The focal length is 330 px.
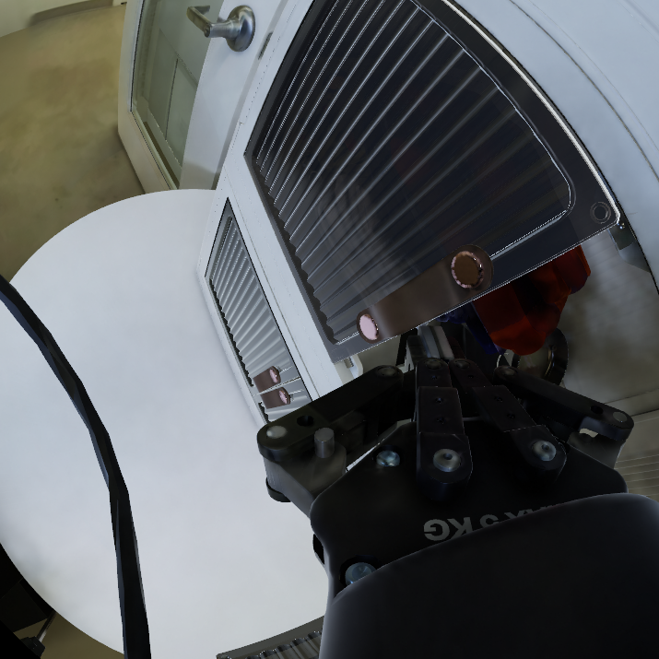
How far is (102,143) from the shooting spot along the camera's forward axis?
1158 millimetres

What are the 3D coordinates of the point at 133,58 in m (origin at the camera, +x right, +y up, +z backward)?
(-0.748, 0.945, -0.763)

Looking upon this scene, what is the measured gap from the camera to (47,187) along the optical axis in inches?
39.22

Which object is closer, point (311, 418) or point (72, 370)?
point (72, 370)

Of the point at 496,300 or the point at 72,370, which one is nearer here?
the point at 72,370

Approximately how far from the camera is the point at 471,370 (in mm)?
116

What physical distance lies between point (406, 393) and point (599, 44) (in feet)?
0.445

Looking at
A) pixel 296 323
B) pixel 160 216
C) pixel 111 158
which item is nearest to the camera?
pixel 296 323

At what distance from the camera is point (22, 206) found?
92.6 centimetres

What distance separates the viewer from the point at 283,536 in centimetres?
46.8

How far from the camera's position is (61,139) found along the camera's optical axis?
1051 mm

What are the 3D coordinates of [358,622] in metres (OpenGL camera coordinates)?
(0.003, -0.043, -0.035)

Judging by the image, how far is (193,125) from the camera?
0.658 meters

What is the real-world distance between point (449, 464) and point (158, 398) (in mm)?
486

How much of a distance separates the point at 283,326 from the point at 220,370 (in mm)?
263

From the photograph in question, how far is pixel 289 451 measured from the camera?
84 mm

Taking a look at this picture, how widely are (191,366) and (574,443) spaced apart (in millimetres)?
501

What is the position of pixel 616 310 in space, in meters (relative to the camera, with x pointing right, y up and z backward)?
(0.318, 0.011, -0.272)

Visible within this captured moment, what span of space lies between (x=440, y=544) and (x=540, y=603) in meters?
0.018

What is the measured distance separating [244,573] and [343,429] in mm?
507

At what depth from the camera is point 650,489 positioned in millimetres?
167

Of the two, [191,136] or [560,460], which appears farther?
[191,136]

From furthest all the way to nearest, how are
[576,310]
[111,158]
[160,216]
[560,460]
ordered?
[111,158]
[160,216]
[576,310]
[560,460]
